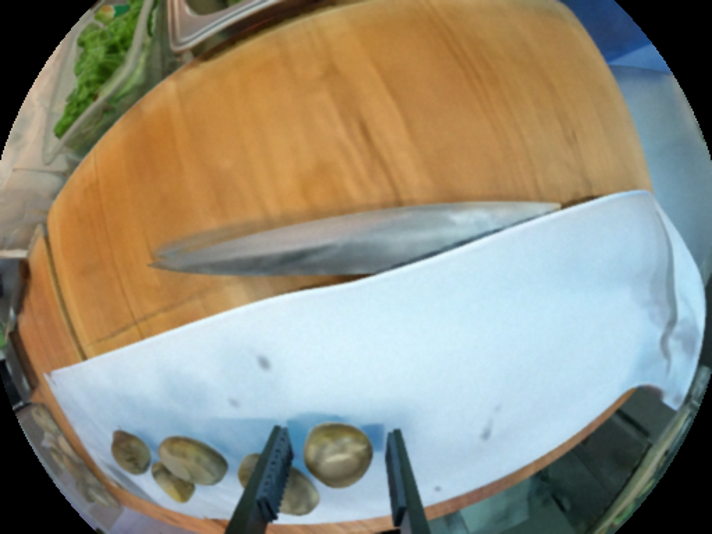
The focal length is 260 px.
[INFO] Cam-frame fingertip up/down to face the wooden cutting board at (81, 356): up
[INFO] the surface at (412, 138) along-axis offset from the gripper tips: 11 millimeters
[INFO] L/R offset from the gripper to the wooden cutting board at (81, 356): left by 222 millimeters
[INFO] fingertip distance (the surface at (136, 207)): 168 millimeters
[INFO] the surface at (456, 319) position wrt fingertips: right by 56 millimeters, up by 69 millimeters and forward by 8 millimeters
